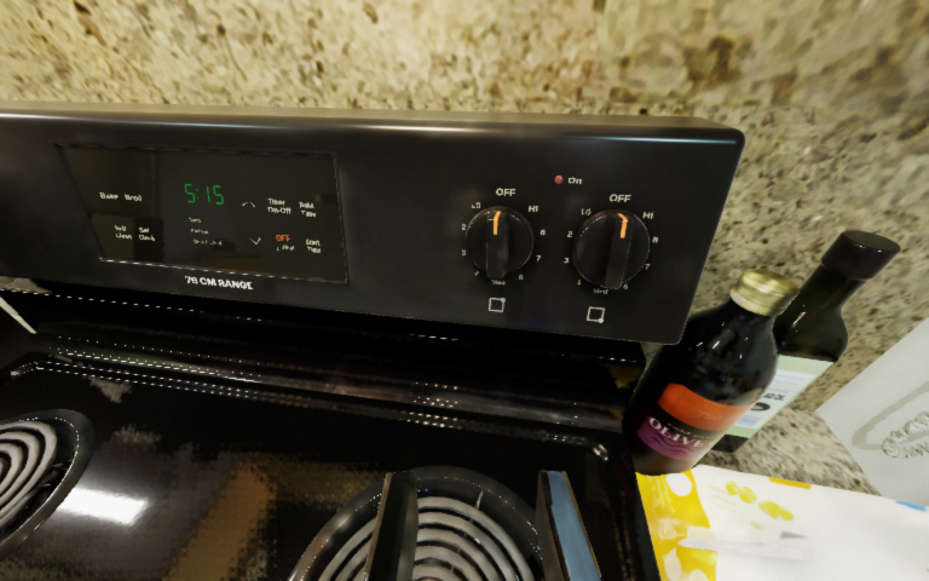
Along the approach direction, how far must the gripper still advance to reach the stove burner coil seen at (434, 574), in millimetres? approx. 98 mm
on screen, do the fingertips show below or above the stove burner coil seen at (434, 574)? above
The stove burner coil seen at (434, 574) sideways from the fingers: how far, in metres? 0.026 m left
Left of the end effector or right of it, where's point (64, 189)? left
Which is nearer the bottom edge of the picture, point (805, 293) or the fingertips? the fingertips
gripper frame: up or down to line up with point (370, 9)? up
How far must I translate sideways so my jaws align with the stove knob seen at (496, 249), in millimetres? 17 mm right
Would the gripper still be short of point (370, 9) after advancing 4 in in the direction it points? yes
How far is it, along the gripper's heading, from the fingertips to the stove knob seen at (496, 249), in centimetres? approx. 13.3 cm
